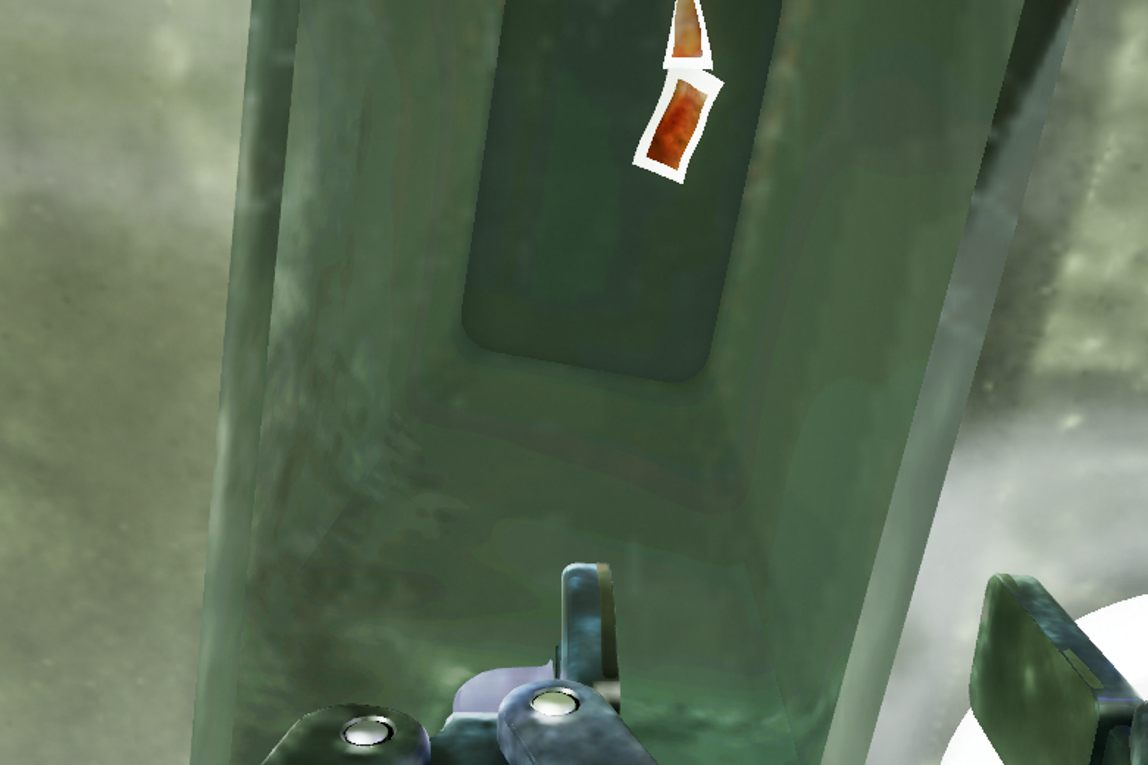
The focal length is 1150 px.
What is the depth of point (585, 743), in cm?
11.2
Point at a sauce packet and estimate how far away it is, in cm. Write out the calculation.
Position in the image: (663, 158)
Edge pixels: (657, 171), (698, 69)
Span in the image = √((698 - 657)² + (171 - 69)²) = 110 px
Actual span ≈ 8.4 cm
Depth = focal length × actual span / span in the image = 1150 × 8.4 / 110 = 87.8 cm
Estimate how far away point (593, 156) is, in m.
0.925
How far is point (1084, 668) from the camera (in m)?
0.136
